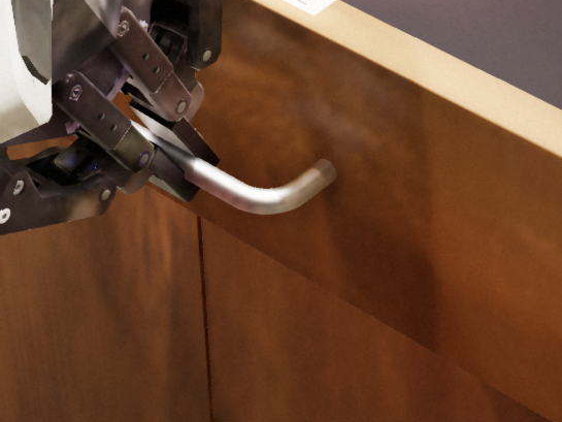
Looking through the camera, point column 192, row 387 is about 1.4 m away.
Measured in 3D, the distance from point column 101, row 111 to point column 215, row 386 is 0.7 m.
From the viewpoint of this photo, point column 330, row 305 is 1.3 m away.
